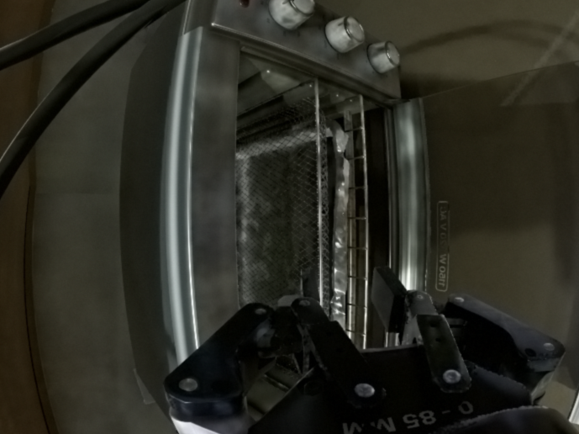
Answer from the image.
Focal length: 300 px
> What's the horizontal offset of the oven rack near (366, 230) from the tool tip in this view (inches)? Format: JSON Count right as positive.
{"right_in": 1.8}
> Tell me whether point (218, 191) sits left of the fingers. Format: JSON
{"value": true}
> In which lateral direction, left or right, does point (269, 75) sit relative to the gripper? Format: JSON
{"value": "left"}
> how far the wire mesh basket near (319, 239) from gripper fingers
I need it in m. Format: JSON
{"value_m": 0.087}
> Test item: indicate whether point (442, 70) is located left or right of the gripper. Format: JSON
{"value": "right"}
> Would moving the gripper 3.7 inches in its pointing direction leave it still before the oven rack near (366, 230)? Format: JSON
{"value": true}
